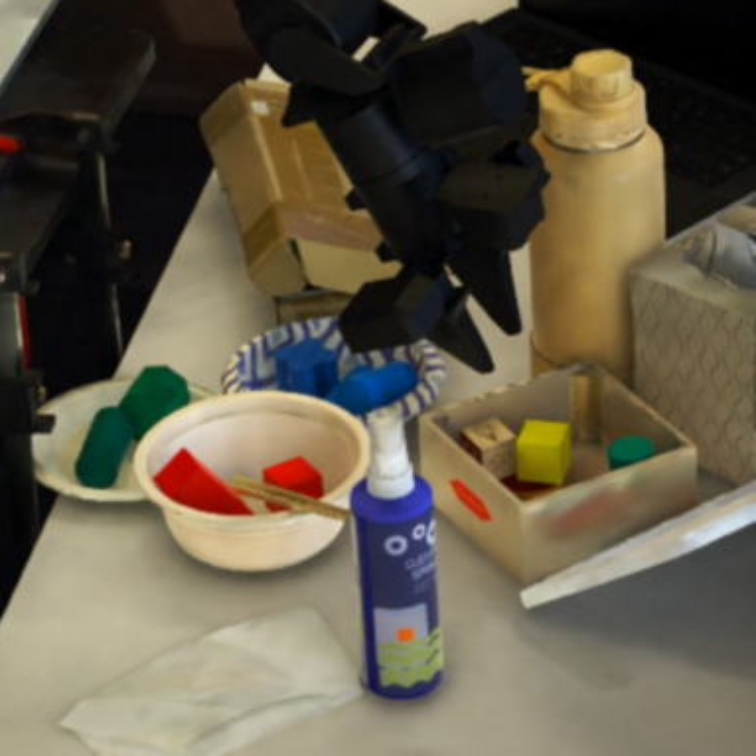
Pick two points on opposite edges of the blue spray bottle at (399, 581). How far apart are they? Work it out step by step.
Actual span ~ 5.0 cm
Endpoints: (355, 584), (437, 579)
Apparent span = sqrt((437 - 355)**2 + (584 - 579)**2) = 82 px
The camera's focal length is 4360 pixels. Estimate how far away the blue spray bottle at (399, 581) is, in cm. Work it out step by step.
Distance = focal length * actual span / apparent span = 4360 * 5.0 / 82 = 265.9 cm
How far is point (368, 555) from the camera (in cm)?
262.5
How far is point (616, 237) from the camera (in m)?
2.845
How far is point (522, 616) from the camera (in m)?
2.742
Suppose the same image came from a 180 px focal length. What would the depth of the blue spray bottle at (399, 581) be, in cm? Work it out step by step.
Distance = focal length * actual span / apparent span = 180 * 5.0 / 82 = 11.0 cm
